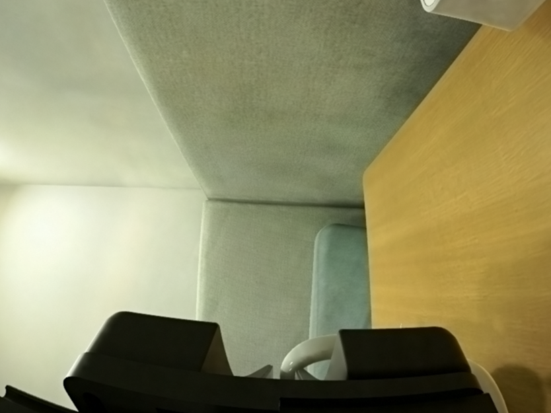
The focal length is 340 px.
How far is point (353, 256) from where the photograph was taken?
3.048ft

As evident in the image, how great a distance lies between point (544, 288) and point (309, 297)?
89.6 centimetres

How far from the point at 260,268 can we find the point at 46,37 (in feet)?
2.68

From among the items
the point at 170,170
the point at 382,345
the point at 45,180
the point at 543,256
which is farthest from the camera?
the point at 45,180

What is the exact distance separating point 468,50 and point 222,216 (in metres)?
0.91

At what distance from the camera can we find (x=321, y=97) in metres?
0.46

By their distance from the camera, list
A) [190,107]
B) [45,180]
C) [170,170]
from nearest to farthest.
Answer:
[190,107]
[170,170]
[45,180]

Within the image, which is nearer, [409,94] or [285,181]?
[409,94]

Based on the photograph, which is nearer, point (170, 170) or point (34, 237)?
point (170, 170)

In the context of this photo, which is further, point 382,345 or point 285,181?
point 285,181

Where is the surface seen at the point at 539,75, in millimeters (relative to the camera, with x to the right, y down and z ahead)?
(137, -69, 132)

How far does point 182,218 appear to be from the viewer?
1.12 m

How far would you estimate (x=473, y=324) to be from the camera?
199mm

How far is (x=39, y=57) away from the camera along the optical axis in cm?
42.5

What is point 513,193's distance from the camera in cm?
16.3

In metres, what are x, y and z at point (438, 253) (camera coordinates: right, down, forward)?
(0.133, 0.039, 0.256)

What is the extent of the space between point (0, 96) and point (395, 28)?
72.1cm

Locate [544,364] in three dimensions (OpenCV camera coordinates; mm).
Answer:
(139, 84, 125)

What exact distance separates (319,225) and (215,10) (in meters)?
0.82

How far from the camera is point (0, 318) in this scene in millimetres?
988

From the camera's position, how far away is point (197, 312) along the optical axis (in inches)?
38.34

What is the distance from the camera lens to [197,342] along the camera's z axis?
47 mm

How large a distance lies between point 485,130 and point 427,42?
19.1 cm
